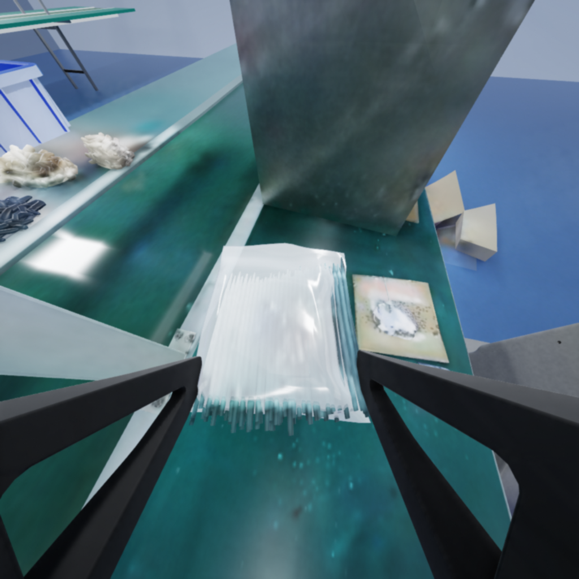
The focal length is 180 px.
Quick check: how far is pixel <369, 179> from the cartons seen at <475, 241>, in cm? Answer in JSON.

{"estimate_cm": 149.9}

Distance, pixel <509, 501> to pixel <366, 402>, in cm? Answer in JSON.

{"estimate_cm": 81.3}

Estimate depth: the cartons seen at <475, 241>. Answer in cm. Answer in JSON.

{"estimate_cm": 124.3}

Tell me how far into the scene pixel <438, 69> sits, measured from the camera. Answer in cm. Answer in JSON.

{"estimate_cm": 20.6}

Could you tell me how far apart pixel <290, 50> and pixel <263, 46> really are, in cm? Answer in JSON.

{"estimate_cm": 3.7}

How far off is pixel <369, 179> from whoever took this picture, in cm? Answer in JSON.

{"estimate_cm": 31.6}

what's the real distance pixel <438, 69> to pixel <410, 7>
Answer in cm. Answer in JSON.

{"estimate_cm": 6.4}

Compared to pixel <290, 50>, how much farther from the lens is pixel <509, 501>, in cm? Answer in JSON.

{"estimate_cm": 22.4}

